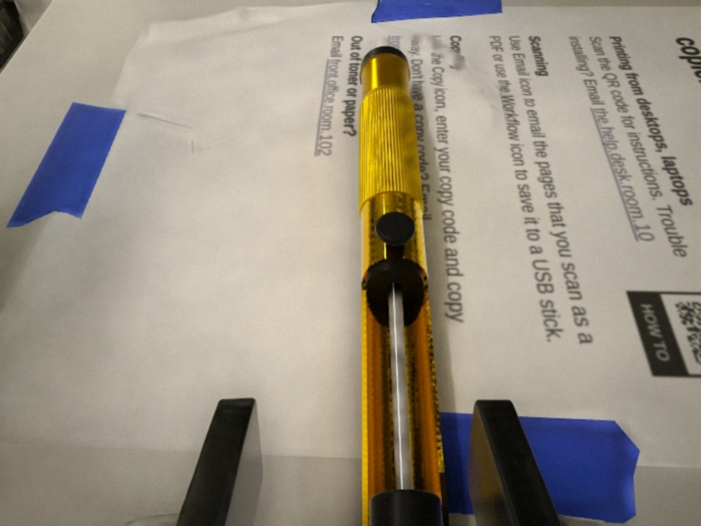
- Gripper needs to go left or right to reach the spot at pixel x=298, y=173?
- left
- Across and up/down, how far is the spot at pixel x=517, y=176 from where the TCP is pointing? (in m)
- 0.056 m right, then 0.025 m up
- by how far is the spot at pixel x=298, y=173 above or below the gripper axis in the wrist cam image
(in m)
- 0.025 m up
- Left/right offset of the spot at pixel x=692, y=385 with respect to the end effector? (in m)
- 0.087 m right
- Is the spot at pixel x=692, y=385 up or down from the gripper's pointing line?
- down
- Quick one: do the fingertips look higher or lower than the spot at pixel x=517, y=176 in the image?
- lower
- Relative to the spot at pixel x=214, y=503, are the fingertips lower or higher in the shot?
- higher
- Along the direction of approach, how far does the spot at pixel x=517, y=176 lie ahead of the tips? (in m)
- 0.099 m
